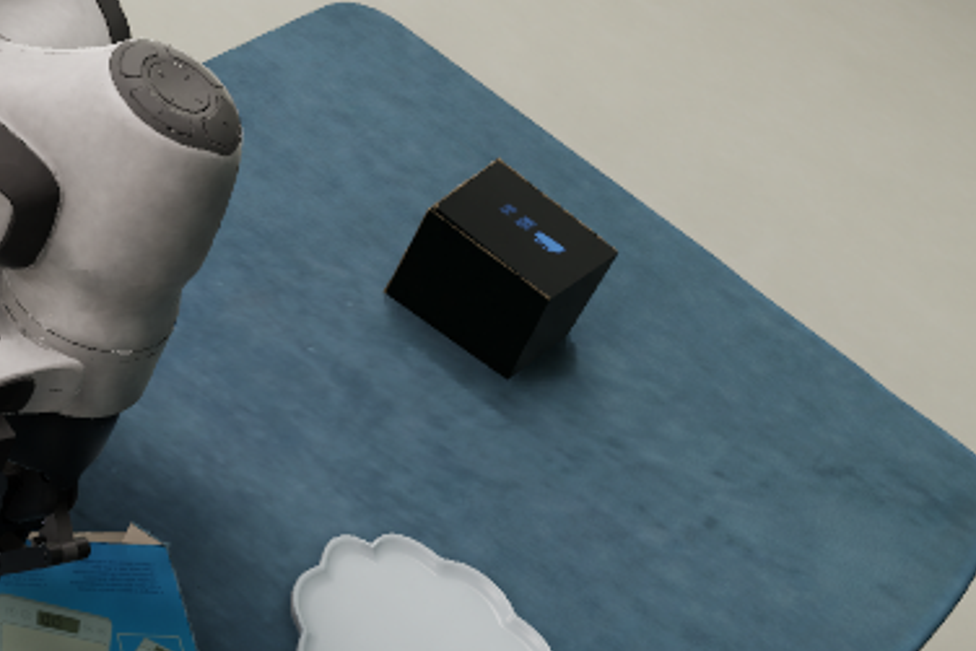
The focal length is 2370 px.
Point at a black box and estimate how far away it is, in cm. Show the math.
Position in the image: (458, 281)
Edge pixels: (449, 339), (550, 198)
Apparent span = √((550 − 449)² + (339 − 198)²) = 173 px
Actual span ≈ 13.3 cm
Depth = focal length × actual span ÷ apparent span = 2370 × 13.3 ÷ 173 = 182.2 cm
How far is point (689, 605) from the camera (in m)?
1.639
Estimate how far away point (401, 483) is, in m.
1.612
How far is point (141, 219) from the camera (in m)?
1.088
